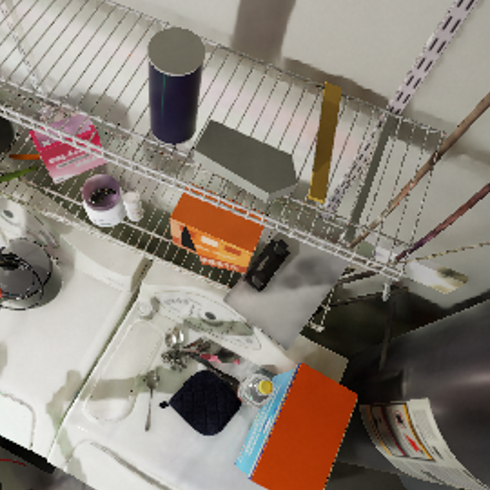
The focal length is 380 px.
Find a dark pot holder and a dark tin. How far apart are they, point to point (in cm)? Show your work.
Dark pot holder: pixel (218, 409), depth ≈ 116.5 cm
Dark tin: pixel (166, 64), depth ≈ 50.0 cm
Difference across the image ≈ 64.5 cm
Depth difference = 116.5 - 50.0 = 66.5 cm
Distance = √(difference across the image² + depth difference²) = √(64.5² + 66.5²) = 92.6 cm
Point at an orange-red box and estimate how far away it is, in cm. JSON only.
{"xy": [307, 447], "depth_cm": 88.6}
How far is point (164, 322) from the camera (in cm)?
124.0
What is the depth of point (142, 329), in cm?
122.1
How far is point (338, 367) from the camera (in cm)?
117.6
